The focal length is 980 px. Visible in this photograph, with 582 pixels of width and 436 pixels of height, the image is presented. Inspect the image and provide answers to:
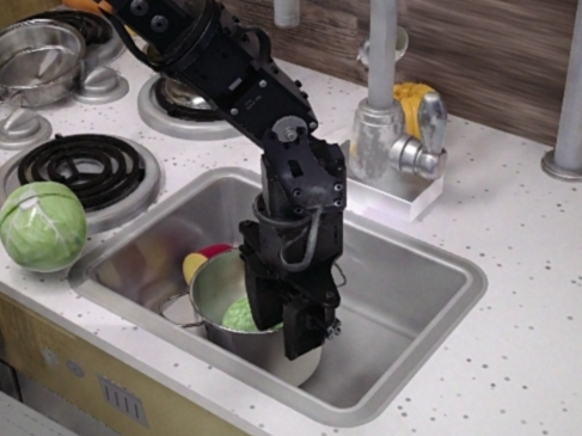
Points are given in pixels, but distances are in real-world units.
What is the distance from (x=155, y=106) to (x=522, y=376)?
0.418m

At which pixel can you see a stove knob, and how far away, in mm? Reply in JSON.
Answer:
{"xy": [100, 75], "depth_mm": 897}

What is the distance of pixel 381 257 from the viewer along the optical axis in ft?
2.377

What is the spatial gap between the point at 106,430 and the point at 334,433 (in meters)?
0.212

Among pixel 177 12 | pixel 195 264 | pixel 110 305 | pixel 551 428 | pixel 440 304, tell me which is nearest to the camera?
pixel 177 12

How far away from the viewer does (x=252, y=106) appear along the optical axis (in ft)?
1.725

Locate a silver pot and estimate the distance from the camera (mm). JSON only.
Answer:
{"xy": [46, 48], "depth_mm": 937}

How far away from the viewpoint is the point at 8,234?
26.05 inches

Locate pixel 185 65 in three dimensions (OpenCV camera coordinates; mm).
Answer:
(-53, -78, 495)

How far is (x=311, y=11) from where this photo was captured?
2.949 ft

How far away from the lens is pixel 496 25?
0.790 meters

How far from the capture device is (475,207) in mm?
749

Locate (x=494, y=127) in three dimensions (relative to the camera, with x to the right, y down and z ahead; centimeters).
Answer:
(17.4, -7.8, 84.1)

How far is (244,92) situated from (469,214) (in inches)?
10.99

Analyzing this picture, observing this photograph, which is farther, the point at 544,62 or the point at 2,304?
the point at 544,62

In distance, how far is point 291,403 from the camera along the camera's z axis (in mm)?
591

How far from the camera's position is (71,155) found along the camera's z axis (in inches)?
31.02

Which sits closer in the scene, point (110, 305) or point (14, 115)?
point (110, 305)

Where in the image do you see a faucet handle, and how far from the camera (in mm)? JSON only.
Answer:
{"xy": [428, 151], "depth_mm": 714}

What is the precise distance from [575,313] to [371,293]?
0.157 m
